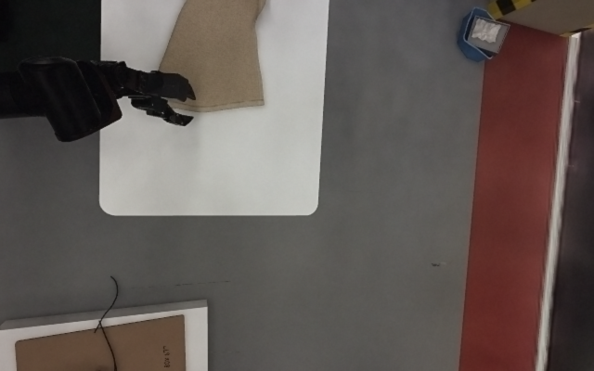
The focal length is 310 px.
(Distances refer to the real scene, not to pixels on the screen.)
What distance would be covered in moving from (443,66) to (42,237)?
243.1 cm

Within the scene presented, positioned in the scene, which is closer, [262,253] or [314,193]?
[314,193]

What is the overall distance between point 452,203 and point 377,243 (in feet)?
2.087

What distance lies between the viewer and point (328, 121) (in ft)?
5.995

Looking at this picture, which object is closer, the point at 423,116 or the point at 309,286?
the point at 309,286

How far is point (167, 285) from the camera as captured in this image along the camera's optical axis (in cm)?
160.8

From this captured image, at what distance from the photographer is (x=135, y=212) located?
0.827m

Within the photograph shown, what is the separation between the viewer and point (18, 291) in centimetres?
140.8

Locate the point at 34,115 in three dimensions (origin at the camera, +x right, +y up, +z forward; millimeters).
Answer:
(-431, 115, 516)

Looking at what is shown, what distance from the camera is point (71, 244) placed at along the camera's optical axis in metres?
1.460

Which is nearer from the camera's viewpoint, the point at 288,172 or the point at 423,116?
the point at 288,172

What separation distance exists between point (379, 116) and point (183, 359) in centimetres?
171.6

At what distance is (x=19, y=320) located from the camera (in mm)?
1403

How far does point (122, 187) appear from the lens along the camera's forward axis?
2.667 feet

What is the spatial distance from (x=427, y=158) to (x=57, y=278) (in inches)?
84.77

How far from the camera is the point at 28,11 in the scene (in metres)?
1.102

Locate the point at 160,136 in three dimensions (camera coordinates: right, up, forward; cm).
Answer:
(-36.3, 12.9, 83.2)
